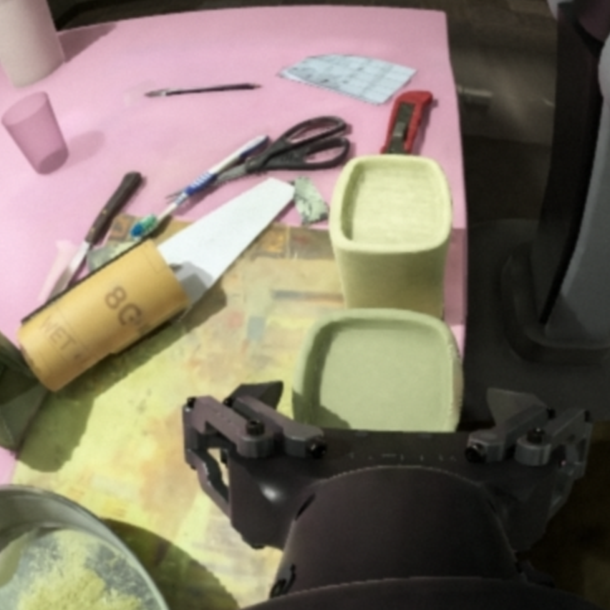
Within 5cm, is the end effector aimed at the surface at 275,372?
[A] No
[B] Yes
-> [A]
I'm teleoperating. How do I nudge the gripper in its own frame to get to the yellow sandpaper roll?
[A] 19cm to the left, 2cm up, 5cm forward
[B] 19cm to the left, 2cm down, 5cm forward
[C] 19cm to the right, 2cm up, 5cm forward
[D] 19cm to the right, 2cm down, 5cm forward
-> [A]
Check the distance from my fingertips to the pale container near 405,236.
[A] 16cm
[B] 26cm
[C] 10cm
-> [C]
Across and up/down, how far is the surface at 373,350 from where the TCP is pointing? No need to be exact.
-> 1cm to the left, 2cm up
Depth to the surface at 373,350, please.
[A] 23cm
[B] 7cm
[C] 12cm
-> [A]
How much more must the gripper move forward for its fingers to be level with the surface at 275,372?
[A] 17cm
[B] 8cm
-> [B]
